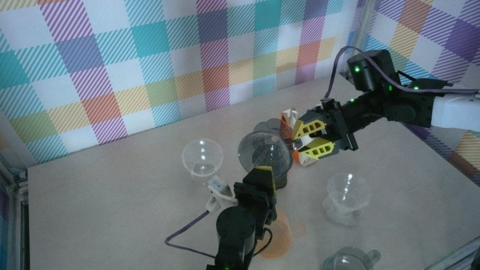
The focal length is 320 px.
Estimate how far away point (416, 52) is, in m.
1.007
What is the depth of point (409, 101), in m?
0.532
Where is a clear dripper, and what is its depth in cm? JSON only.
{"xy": [341, 191], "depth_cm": 81.8}
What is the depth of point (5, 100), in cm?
78.7
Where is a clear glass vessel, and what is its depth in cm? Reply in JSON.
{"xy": [207, 160], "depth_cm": 81.4}
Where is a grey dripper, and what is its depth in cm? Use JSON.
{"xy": [259, 154], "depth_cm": 66.2}
